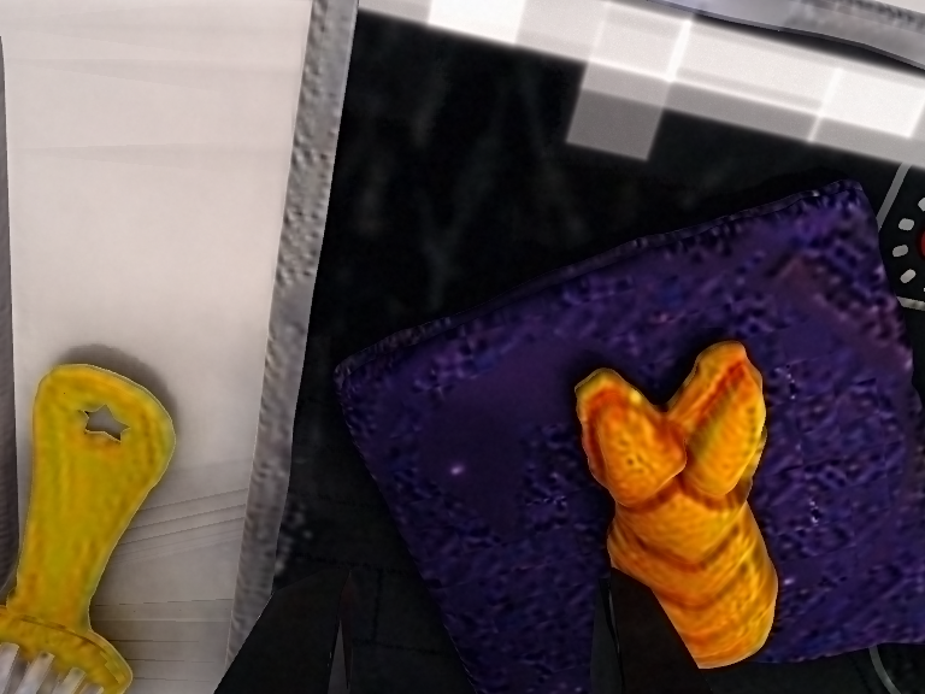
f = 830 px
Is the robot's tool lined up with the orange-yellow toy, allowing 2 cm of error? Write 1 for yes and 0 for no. 0
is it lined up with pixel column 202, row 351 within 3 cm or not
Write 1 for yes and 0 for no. 0
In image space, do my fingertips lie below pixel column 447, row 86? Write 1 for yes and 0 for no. 1
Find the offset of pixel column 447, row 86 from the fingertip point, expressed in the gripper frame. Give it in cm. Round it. 0 cm to the left, 8 cm up and 4 cm forward
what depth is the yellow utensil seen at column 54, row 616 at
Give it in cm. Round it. About 18 cm
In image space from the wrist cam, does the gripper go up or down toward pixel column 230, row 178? Up
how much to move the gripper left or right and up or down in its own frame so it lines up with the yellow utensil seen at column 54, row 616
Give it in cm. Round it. 9 cm to the left and 3 cm down
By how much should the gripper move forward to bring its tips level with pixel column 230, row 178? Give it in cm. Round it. About 4 cm
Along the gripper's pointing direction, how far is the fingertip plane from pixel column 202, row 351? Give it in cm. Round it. About 4 cm
